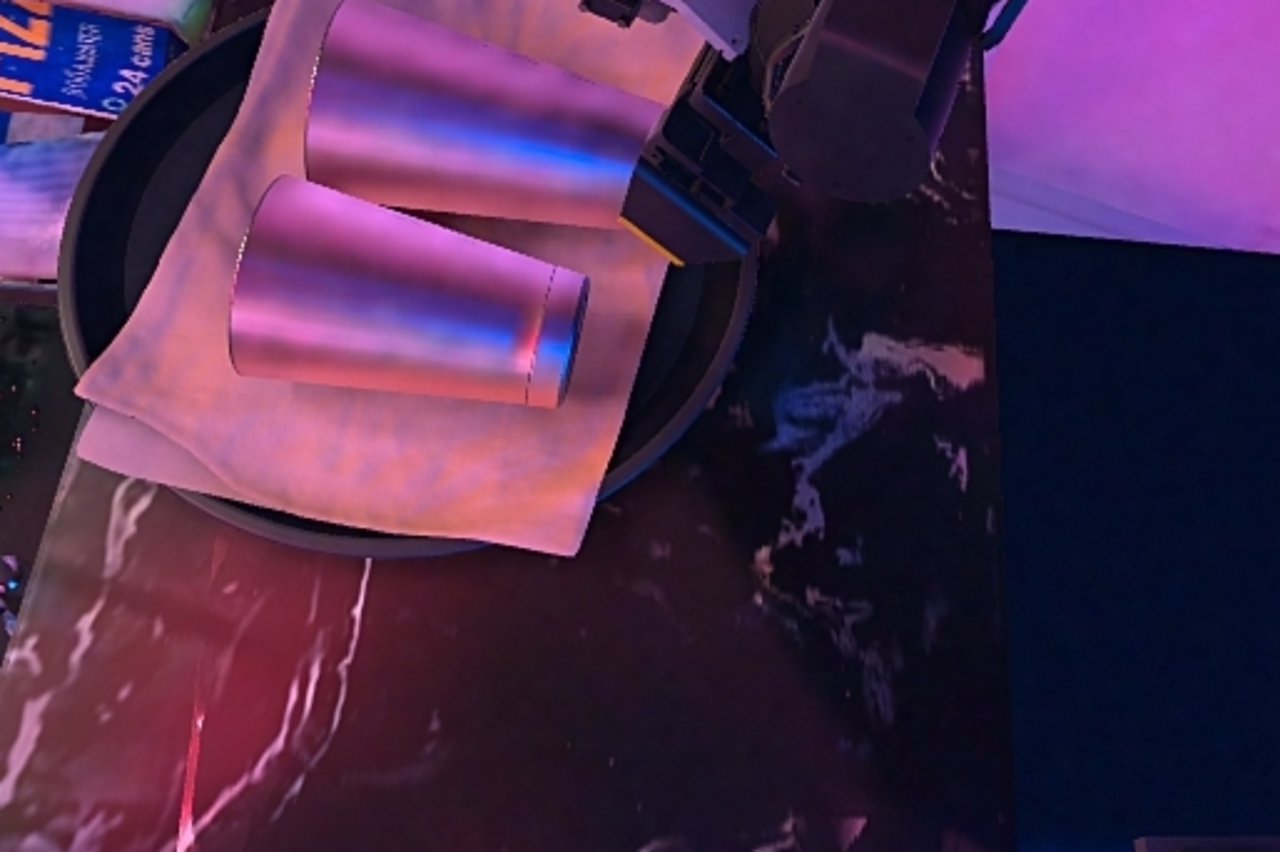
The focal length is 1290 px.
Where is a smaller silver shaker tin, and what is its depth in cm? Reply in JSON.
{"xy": [384, 302], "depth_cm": 52.2}
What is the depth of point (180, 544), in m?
0.548
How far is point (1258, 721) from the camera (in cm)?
89.6
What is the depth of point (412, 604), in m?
0.547
